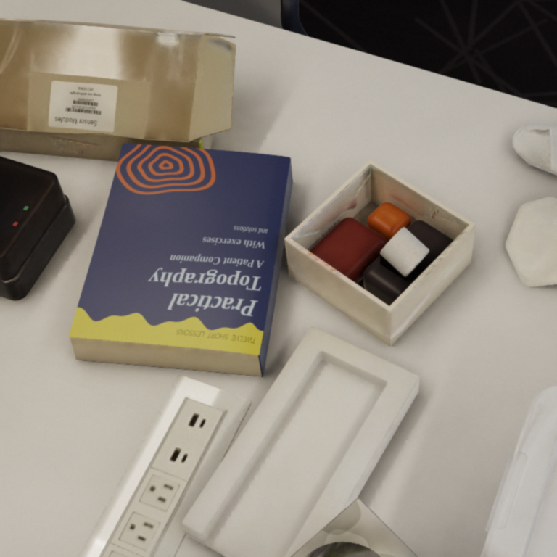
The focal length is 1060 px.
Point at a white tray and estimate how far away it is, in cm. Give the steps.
Location: (336, 440)
Edges: (249, 419), (359, 492)
Apparent span = √((359 - 249)² + (492 - 419)²) = 132 px
Real span ≈ 11.7 cm
Distance from the camera = focal length × real span / apparent span = 1060 × 11.7 / 132 = 94.0 cm
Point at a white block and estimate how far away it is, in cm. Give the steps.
Location: (401, 252)
Edges: (391, 239), (418, 264)
Apparent span = √((418 - 391)² + (264 - 239)²) = 37 px
Real span ≈ 3.4 cm
Distance from the camera = focal length × real span / apparent span = 1060 × 3.4 / 37 = 97.4 cm
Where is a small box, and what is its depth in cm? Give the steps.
Location: (331, 212)
Edges: (319, 206), (441, 292)
Apparent span = √((441 - 319)² + (292 - 206)²) = 149 px
Real span ≈ 14.5 cm
Distance from the camera = focal length × real span / apparent span = 1060 × 14.5 / 149 = 103.2 cm
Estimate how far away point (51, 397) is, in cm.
100.9
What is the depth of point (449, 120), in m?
1.166
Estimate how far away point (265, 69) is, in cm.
123.4
